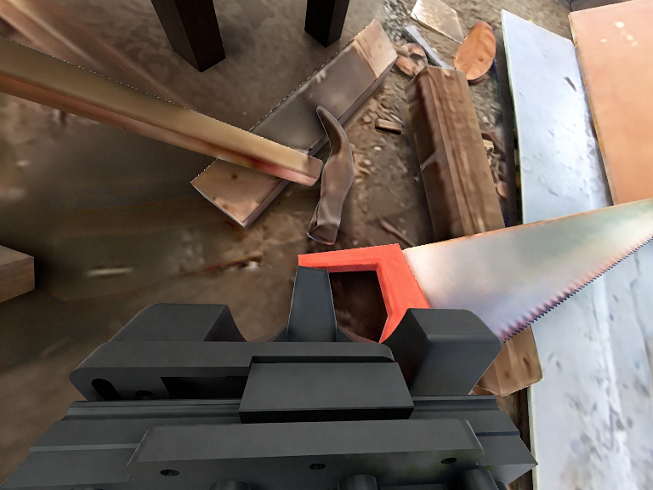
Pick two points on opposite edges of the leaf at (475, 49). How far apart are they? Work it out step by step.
True span ≈ 6.8 cm
Opposite edges: (462, 42), (493, 61)
Span in the image = √((493 - 462)² + (61 - 42)²) = 36 px
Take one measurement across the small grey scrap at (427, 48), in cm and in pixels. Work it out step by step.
True span ≈ 10.0 cm
Opposite edges: (405, 24), (443, 65)
Span in the image = √((443 - 405)² + (65 - 24)²) = 56 px
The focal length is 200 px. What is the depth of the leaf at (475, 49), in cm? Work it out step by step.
Distance = focal length · true span / span in the image = 200 · 6.8 / 36 = 37.8 cm
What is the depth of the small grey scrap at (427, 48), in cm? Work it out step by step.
Distance = focal length · true span / span in the image = 200 · 10.0 / 56 = 35.7 cm
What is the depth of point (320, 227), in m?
0.187
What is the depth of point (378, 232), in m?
0.228
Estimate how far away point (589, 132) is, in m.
0.323
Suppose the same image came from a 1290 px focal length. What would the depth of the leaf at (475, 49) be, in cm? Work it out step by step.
Distance = focal length · true span / span in the image = 1290 · 6.8 / 36 = 243.7 cm
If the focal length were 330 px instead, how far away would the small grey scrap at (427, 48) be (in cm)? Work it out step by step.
Distance = focal length · true span / span in the image = 330 · 10.0 / 56 = 58.9 cm
